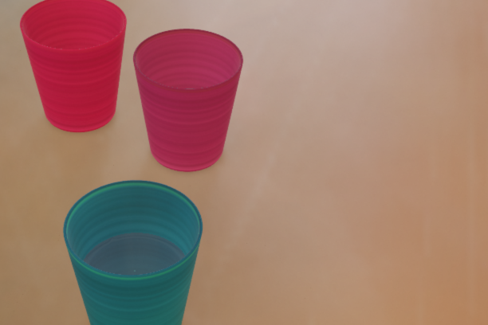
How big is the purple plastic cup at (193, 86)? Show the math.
Physical span ≈ 10.1 cm
Edge pixels: (182, 28), (208, 166)
Span in pixels = √((208 - 182)² + (166 - 28)²) = 140 px
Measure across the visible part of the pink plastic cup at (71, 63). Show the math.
Physical span ≈ 6.5 cm
Edge pixels: (30, 63), (121, 63)
Span in pixels = 121 - 30 = 91 px
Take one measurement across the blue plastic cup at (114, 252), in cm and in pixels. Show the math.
Physical span ≈ 6.8 cm
Edge pixels: (68, 252), (197, 252)
Span in pixels = 197 - 68 = 129 px
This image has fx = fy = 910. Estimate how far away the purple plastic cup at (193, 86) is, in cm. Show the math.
Distance = focal length × physical span / span in pixels = 910 × 10.1 / 140 = 65.7 cm
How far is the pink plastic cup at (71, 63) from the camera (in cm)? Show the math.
Distance = focal length × physical span / span in pixels = 910 × 6.5 / 91 = 65.0 cm
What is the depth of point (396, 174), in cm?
67.1
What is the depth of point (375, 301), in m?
0.575
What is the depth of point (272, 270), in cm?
59.1
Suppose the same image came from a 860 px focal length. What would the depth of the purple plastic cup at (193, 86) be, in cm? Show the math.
Distance = focal length × physical span / span in pixels = 860 × 10.1 / 140 = 62.0 cm
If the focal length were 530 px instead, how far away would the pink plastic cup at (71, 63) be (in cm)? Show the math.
Distance = focal length × physical span / span in pixels = 530 × 6.5 / 91 = 37.9 cm
